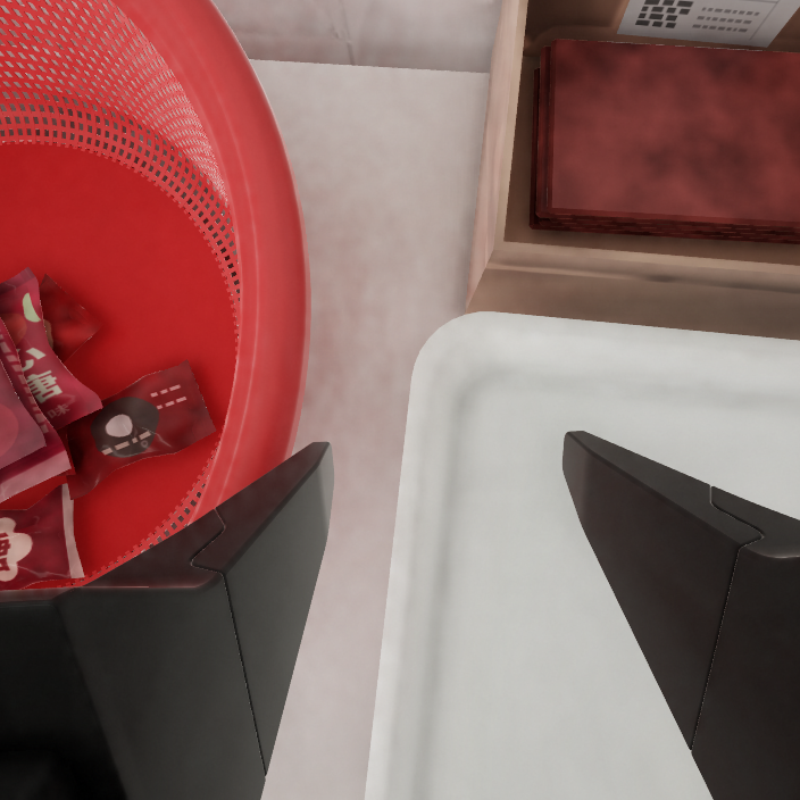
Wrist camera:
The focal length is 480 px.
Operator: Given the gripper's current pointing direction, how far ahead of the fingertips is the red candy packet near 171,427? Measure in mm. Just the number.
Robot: 109
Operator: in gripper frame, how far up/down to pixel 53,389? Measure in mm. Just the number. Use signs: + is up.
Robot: -24
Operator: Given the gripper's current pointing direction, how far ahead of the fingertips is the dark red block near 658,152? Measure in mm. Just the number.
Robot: 151
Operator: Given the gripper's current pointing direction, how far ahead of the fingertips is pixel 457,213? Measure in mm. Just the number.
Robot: 171
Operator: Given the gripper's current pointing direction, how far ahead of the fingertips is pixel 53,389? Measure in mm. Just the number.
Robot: 108
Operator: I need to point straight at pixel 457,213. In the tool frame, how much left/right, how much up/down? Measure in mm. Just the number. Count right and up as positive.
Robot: 19, 49
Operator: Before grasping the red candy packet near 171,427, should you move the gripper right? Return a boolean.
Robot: False
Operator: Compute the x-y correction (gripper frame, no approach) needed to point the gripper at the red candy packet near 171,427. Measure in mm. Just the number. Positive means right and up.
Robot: -120, -45
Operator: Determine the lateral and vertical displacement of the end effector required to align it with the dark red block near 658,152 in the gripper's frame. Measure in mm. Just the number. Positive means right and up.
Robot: 115, 78
